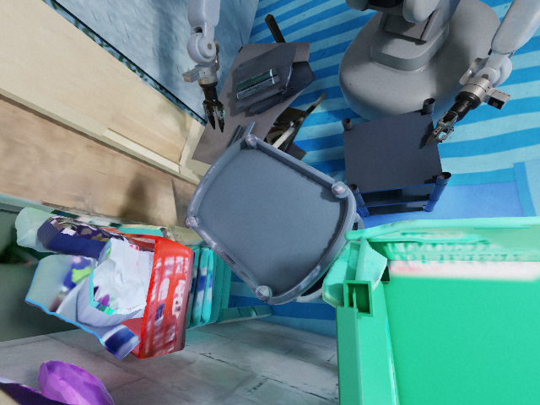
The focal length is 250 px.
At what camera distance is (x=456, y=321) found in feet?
1.22

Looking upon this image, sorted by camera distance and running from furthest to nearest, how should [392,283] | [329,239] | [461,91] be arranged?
[461,91], [329,239], [392,283]

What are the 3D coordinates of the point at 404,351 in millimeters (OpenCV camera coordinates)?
(210, 233, 391)

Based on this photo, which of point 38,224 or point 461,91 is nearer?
point 38,224

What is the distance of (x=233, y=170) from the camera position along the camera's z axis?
73.5cm

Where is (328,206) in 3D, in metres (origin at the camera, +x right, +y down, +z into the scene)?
(0.136, 0.009, 0.579)

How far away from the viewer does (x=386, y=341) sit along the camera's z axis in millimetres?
382

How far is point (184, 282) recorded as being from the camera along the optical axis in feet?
2.13

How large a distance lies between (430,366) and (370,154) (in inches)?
25.94

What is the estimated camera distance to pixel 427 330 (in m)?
0.39

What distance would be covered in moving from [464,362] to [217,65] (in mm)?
1045

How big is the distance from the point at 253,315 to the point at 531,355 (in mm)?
955

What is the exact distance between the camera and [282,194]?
642 mm

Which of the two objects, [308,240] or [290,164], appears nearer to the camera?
[308,240]

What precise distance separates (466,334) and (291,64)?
3.478ft

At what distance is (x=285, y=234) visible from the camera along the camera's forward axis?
60.2 centimetres

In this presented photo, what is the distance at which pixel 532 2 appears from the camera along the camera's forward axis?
616 mm
